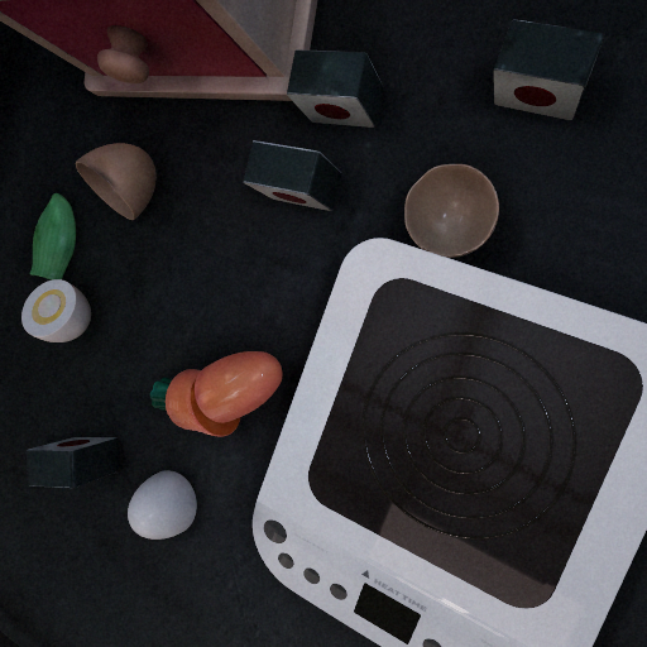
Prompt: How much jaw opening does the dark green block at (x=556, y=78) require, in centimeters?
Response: ~3.6 cm.

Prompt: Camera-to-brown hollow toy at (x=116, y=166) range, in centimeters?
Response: ~27.4 cm.

